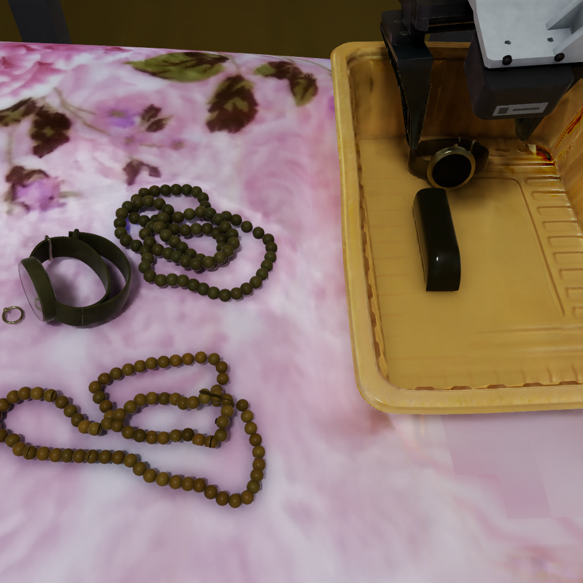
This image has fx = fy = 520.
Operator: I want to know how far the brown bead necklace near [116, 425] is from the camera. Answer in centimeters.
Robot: around 28.7 cm
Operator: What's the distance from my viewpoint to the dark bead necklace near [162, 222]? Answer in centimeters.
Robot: around 35.6 cm
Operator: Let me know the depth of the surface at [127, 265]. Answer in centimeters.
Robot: around 33.1 cm
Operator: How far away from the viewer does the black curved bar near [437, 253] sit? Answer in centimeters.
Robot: around 33.7 cm
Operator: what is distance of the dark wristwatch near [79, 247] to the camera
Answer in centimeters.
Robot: around 33.5 cm
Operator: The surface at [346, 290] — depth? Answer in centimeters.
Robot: around 27.8 cm
